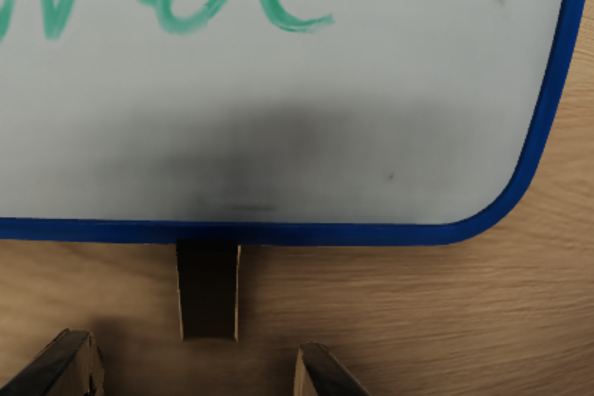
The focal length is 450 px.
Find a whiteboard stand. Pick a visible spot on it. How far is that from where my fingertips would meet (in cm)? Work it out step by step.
Where the fingertips would meet: pixel (196, 360), depth ≈ 9.5 cm
Whiteboard stand: pixel (214, 304), depth ≈ 9.2 cm
Forward = object depth − fingertip depth = 9.2 − 9.5 = -0.3 cm
Right of the fingertips ≈ 0.4 cm
Down from the fingertips ≈ -1.4 cm
Straight-line distance = √(forward² + right² + down²) = √((-0.3)² + 0.4² + (-1.4)²) = 1.5 cm
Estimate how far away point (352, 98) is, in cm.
7.9
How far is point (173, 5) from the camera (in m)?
0.069
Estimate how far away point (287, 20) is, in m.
0.071
